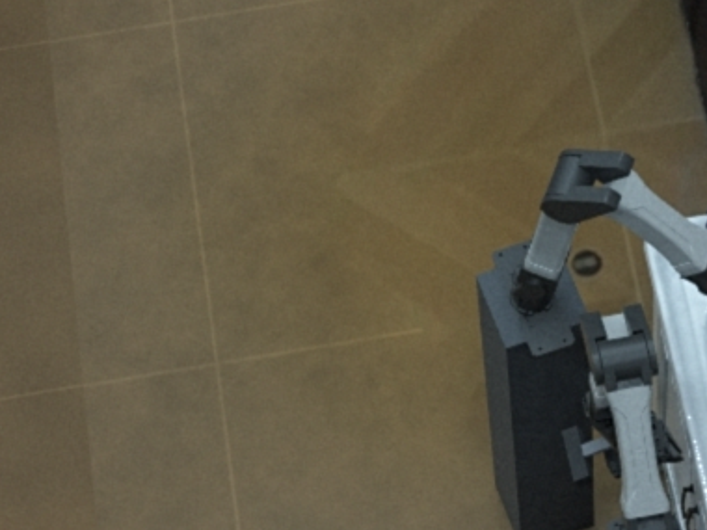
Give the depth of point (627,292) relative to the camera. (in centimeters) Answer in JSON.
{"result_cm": 509}

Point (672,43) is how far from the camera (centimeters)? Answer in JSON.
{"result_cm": 536}

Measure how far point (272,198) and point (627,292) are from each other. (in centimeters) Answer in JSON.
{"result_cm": 72}

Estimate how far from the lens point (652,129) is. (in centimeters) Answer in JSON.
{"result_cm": 527}

